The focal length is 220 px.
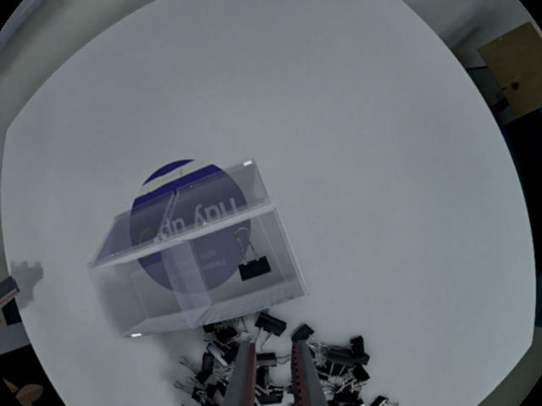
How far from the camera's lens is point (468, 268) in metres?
0.174

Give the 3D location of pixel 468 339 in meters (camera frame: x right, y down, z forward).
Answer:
(0.252, 0.174, 0.161)

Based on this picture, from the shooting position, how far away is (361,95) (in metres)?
0.202

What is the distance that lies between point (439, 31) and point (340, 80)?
99.5 centimetres

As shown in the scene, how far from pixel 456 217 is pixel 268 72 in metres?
0.260

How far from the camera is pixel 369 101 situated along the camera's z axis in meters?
0.201

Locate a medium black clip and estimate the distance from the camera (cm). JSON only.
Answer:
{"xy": [348, 361], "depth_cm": 15.1}

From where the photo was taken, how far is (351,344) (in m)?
0.168

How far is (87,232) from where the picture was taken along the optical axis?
0.639 feet

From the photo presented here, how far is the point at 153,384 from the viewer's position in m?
0.170

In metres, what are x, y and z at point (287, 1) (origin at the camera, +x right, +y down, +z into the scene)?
(0.024, -0.294, 0.226)

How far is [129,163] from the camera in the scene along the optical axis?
202 mm

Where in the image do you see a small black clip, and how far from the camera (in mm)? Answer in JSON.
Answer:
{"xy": [359, 376], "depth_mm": 144}

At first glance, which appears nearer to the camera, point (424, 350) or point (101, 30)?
point (424, 350)

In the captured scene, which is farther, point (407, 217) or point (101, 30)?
point (101, 30)

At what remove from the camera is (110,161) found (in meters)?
0.204

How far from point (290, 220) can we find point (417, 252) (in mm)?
131

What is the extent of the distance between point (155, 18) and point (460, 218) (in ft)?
1.681

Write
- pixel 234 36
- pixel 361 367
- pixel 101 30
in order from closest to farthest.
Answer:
pixel 361 367 < pixel 234 36 < pixel 101 30
